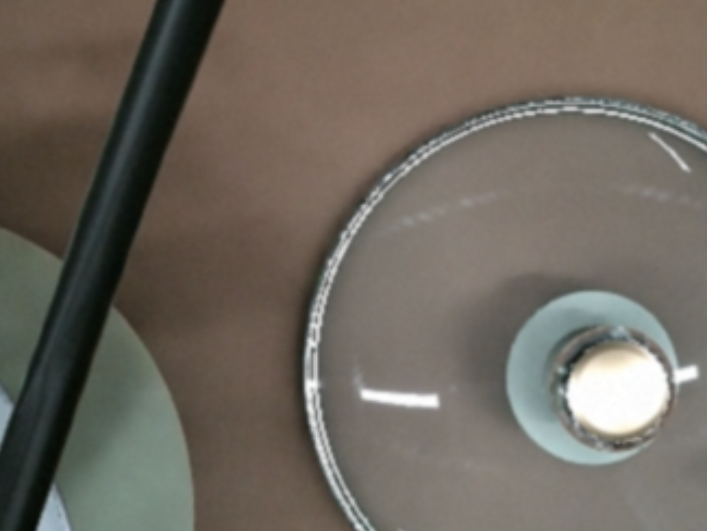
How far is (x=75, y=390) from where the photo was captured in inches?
2.71

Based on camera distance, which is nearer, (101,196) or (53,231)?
(101,196)

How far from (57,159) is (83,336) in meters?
0.298

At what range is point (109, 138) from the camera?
65 millimetres

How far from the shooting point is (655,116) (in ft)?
1.076

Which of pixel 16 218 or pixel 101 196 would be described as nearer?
pixel 101 196

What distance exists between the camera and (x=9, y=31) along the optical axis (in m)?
0.339

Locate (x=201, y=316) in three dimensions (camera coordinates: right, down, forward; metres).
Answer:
(-0.068, 0.022, 0.341)

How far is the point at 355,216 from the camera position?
1.079 feet

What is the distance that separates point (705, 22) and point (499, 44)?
0.312 ft

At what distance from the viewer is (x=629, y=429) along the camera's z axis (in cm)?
27.6

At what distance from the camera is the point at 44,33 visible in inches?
13.35

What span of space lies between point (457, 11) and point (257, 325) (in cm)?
16.7

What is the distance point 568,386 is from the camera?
277 millimetres

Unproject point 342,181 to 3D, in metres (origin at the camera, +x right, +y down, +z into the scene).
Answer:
(-0.005, -0.038, 0.338)

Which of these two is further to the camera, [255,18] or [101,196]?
[255,18]

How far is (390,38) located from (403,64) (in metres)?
0.013

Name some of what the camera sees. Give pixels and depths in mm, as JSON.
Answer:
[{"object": "clear glass pot lid", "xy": [477, 347], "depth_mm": 307}]
